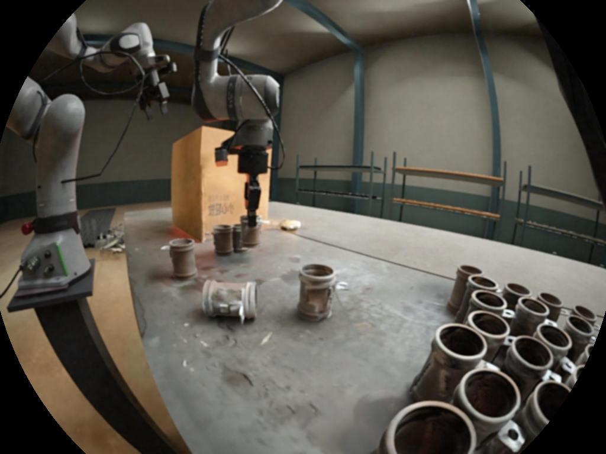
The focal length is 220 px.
From the viewpoint, the surface at [98, 324] is farther than the surface at [337, 304] by approximately 746 mm.
The head tube at [252, 240] appears at a camera distance of 530 mm.
From the viewpoint of this photo, the surface at [184, 423] is 118 mm away.
Looking through the camera, the surface at [338, 307] is about 358 mm away.
Looking through the camera, the surface at [208, 411] is about 140 mm away.
From the viewpoint of this photo, the surface at [376, 344] is 258 mm away.
